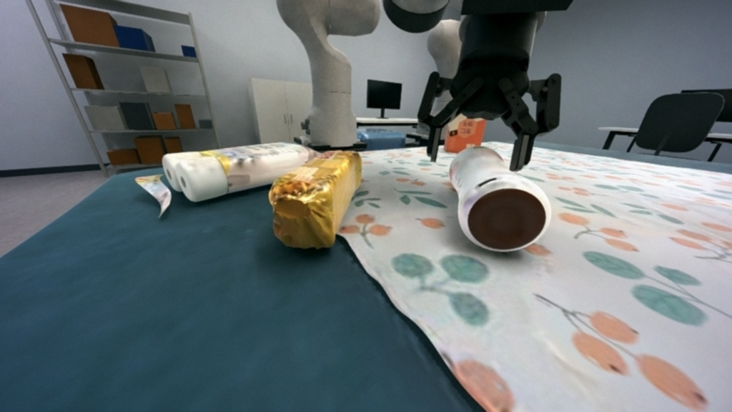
Can you tell if the golden biscuit pack at 317,199 is more than 6.8 cm away from the camera?
(A) Yes (B) No
Answer:
A
Can you tell if the white bottle at 483,178 is more than 8.3 cm away from the camera?
(A) No (B) Yes
Answer:
B
Can you tell if the surface at 93,383 is more than 5 cm away from the camera?
(A) Yes (B) No
Answer:
A
Can you tell if the surface at 306,187 is more than 23 cm away from the camera?
(A) Yes (B) No
Answer:
B
Can you tell if the surface at 557,317 is more than 30 cm away from the camera?
(A) Yes (B) No
Answer:
B
Can you tell if the surface at 600,169 is more than 120 cm away from the camera?
(A) No (B) Yes
Answer:
A
How far is the surface at 592,349 from where the picture was taken?
(A) 8 cm (B) 11 cm (C) 5 cm (D) 3 cm
Answer:
B
